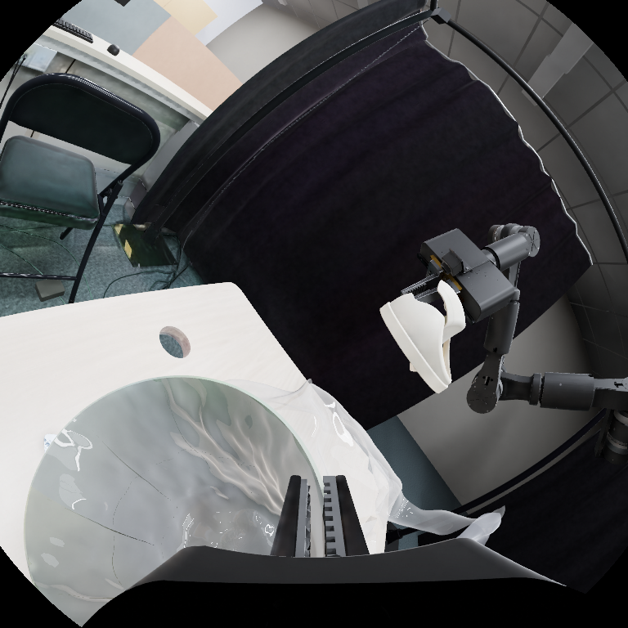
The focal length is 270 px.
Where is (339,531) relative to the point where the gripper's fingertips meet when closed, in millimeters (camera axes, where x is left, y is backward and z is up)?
(-5, 26, 12)

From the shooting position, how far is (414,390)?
1532 mm

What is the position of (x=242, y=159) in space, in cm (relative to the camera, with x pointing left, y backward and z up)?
(41.1, -133.3, 89.0)

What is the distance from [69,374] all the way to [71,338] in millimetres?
41

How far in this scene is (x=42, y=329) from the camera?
16.7 centimetres

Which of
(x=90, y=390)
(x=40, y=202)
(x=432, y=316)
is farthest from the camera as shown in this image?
(x=40, y=202)

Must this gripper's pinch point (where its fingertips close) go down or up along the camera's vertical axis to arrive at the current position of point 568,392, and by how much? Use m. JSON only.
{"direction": "down", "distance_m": 0.098}

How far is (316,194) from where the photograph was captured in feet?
4.36

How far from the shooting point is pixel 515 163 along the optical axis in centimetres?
106.7

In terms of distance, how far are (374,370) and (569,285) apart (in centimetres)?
139.8

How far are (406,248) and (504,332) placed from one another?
0.99m

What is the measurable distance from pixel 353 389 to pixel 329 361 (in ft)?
0.76

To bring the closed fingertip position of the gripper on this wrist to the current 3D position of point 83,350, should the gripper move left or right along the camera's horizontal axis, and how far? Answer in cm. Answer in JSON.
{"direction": "left", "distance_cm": 23.7}

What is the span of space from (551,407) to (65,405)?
0.79 meters

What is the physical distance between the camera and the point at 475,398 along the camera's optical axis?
49.9 centimetres

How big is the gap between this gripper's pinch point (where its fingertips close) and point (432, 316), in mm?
244

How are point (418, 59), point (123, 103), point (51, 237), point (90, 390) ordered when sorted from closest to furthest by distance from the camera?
point (90, 390)
point (123, 103)
point (51, 237)
point (418, 59)

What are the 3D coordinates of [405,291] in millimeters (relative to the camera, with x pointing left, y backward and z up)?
(-122, -345, 30)

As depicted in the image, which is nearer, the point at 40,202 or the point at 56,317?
the point at 56,317

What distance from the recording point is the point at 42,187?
1.300 feet

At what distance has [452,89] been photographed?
102.9 cm

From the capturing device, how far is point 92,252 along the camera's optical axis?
0.93 meters

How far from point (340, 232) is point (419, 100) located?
0.92 meters

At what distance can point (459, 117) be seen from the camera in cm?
104.3

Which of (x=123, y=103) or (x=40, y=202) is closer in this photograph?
(x=123, y=103)

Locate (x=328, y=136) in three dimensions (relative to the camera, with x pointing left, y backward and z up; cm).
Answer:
(-7.8, -125.2, 97.5)

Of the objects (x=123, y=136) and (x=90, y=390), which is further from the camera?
(x=123, y=136)
